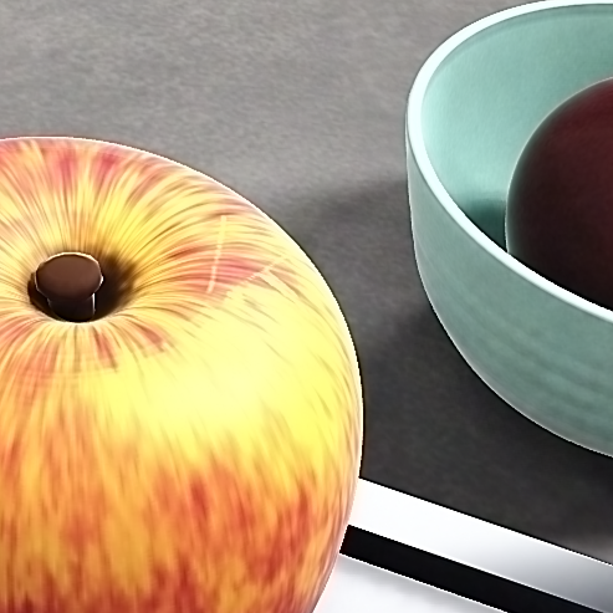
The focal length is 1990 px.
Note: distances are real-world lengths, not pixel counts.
How far does the point at 224,275 sit from the point at 414,611?

Roughly 0.079 m.

What's the camera depth reading for the point at 520,444?

Roughly 0.424 m.

Of the point at 224,275 and the point at 115,35, which is a longer way from the camera?

The point at 115,35.

Is the point at 414,611 in excess of 0.7 m from the lens? Write 1 for yes and 0 for no.

0

between the point at 394,573 and the point at 96,64 which is further from camera

The point at 96,64.

From this vantage point, how far off is the point at 197,194?

Roughly 0.244 m.

